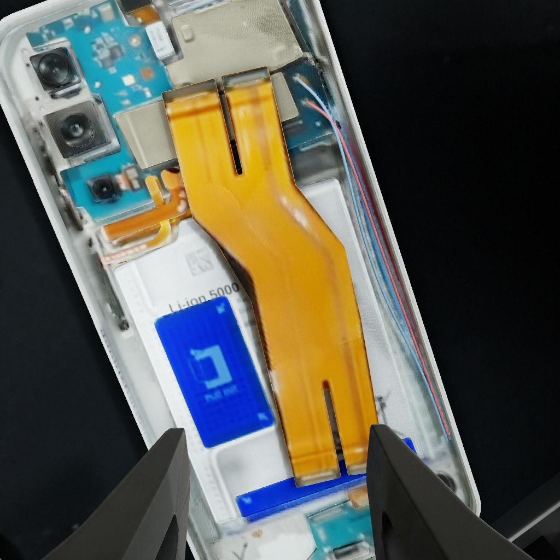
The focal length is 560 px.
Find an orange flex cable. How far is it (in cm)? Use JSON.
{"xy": [274, 249], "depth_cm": 13.6}
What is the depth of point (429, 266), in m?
0.149
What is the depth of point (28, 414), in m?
0.150
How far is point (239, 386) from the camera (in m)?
0.144
